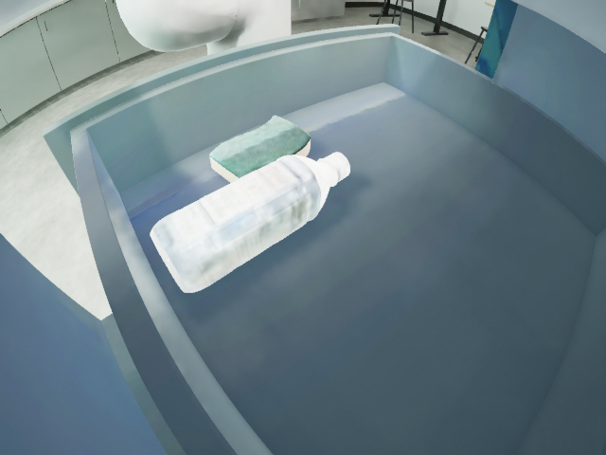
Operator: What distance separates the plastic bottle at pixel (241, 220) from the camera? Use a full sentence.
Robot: The photo places the plastic bottle at pixel (241, 220) at a depth of 8.8 inches.
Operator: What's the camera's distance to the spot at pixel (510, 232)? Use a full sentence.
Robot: Seen from the camera, the spot at pixel (510, 232) lies at a depth of 11.8 inches.
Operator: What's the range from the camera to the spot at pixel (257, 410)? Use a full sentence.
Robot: The spot at pixel (257, 410) appears at a camera distance of 7.4 inches.
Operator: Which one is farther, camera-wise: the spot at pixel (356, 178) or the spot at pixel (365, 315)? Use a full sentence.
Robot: Comparing how far the spot at pixel (356, 178) and the spot at pixel (365, 315) are from the camera, the farther is the spot at pixel (356, 178).
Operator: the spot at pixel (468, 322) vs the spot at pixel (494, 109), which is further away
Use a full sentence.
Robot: Between the spot at pixel (468, 322) and the spot at pixel (494, 109), the more distant from the lens is the spot at pixel (494, 109).
